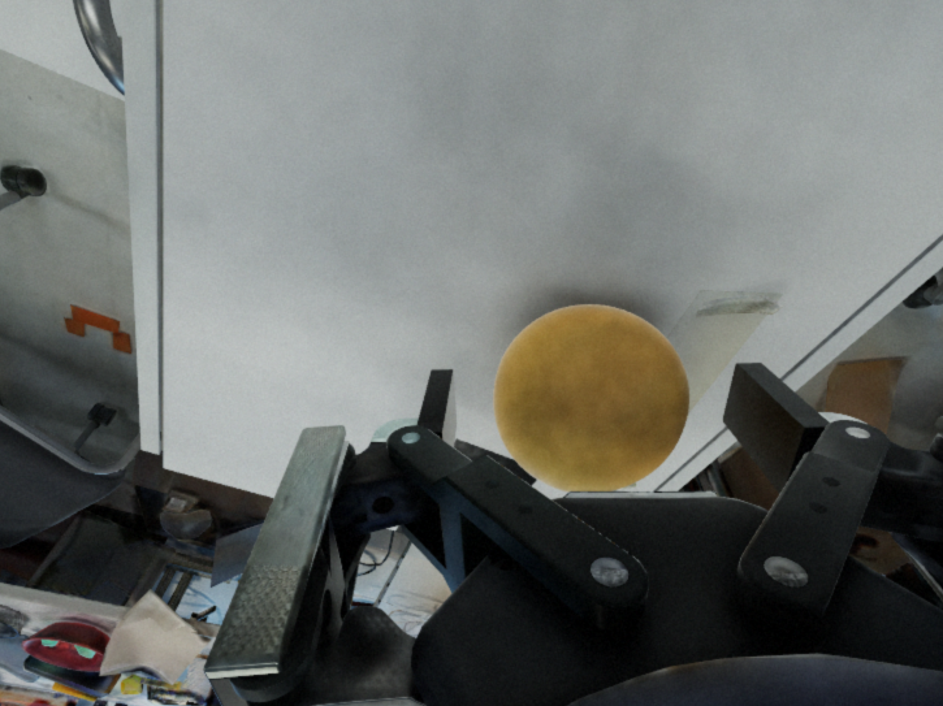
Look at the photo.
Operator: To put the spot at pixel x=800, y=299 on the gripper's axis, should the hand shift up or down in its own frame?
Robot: Up
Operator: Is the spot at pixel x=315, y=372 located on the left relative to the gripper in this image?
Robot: Yes
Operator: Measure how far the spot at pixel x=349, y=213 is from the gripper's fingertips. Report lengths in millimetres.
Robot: 96 mm
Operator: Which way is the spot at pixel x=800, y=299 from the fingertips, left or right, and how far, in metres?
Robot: Right 0.078 m
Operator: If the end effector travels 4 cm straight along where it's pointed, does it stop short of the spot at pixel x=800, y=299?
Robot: No
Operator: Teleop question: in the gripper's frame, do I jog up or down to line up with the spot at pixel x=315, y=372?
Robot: Down
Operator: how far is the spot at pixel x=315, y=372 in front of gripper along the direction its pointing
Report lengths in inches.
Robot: 1.2 in
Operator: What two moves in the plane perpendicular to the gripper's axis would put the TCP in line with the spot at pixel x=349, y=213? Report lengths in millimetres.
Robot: Left 80 mm, up 50 mm
